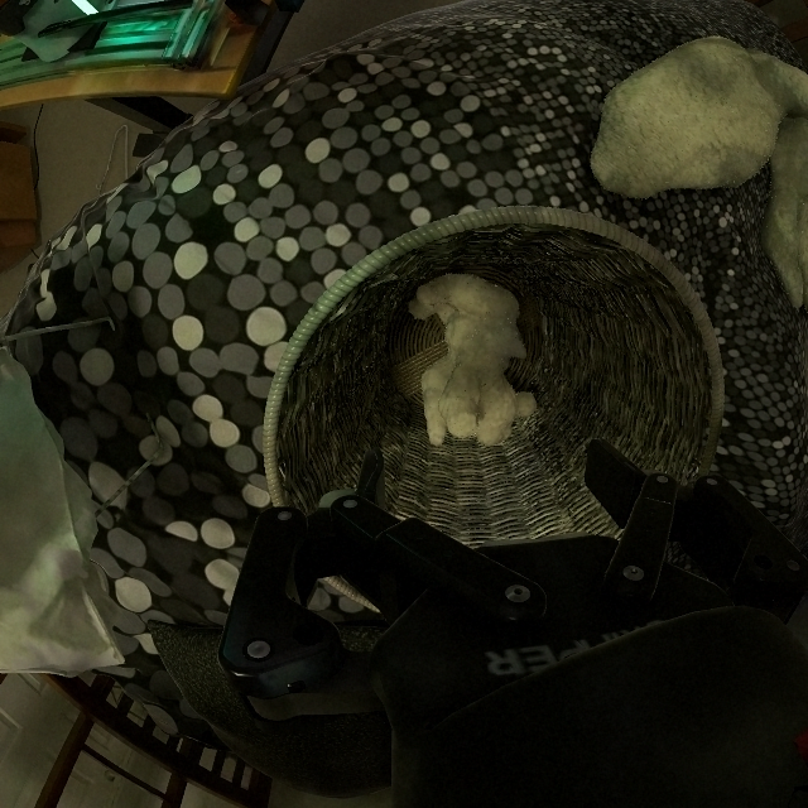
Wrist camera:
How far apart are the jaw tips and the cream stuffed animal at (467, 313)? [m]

0.229 m.

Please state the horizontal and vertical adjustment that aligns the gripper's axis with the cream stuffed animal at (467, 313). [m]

Right: 0.028 m / up: 0.040 m.

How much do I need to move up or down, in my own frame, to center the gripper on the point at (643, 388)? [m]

Up: 0.003 m.

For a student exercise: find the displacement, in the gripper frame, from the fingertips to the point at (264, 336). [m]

Left: 0.185 m / up: 0.015 m / forward: 0.267 m.

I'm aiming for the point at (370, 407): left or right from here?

Left.

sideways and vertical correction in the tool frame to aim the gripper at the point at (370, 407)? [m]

Left: 0.065 m / down: 0.048 m.

